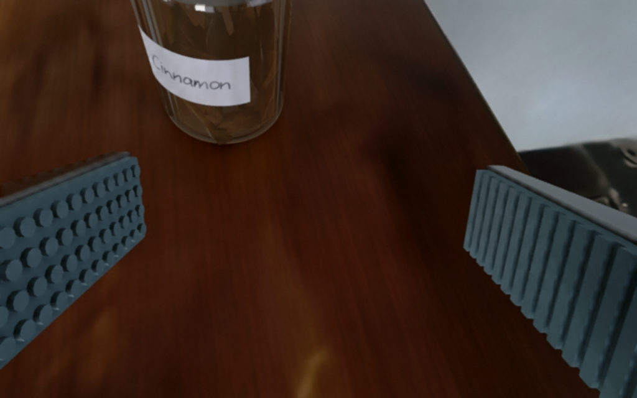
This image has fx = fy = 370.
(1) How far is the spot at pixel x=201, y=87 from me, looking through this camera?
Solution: Roughly 7.2 inches from the viewpoint.
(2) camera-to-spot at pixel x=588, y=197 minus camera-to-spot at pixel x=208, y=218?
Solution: Close to 37.0 inches.
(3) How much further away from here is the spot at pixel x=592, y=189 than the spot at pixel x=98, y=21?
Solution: Just about 35.2 inches.
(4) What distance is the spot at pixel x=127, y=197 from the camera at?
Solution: It's about 3.5 inches away.
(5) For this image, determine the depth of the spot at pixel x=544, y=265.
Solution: Estimated at 2.7 inches.
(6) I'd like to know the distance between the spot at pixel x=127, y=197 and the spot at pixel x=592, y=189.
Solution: Looks like 55.1 inches.
